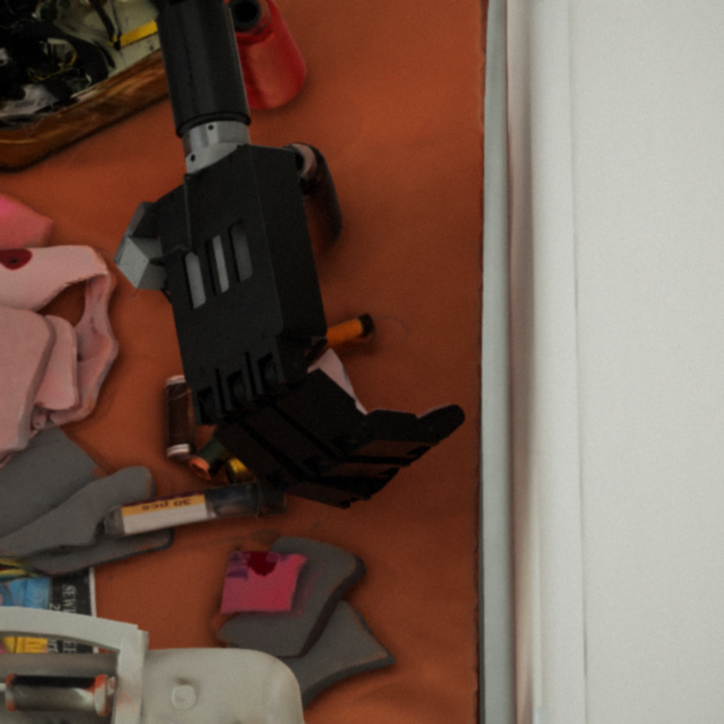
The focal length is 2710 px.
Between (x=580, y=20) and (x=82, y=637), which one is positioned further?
(x=82, y=637)

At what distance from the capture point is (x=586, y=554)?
1106mm

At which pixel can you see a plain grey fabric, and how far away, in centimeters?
(347, 641), 182.2 centimeters

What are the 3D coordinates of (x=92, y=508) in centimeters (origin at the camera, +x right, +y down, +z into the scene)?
(-18.5, 10.1, 186.1)

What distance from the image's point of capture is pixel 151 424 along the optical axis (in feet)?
6.253

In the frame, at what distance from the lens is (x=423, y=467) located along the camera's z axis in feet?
6.200

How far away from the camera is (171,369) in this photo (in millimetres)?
1923

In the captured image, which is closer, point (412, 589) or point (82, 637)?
point (82, 637)

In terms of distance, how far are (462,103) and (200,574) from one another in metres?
0.410

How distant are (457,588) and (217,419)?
0.712 feet

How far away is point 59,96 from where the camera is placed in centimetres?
199.2

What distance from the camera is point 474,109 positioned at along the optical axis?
6.567ft

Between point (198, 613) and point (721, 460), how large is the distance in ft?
4.111

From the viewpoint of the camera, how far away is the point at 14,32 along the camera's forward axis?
2.018 metres

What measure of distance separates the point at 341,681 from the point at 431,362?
0.243 meters

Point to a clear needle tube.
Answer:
(166, 514)

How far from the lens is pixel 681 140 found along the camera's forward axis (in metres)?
0.714

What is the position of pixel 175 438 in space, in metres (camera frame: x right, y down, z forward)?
(-0.130, 0.053, 1.885)

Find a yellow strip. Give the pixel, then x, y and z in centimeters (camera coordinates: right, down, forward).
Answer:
(132, 37), at (-17.1, -24.2, 202.4)

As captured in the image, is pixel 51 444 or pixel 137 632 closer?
pixel 137 632
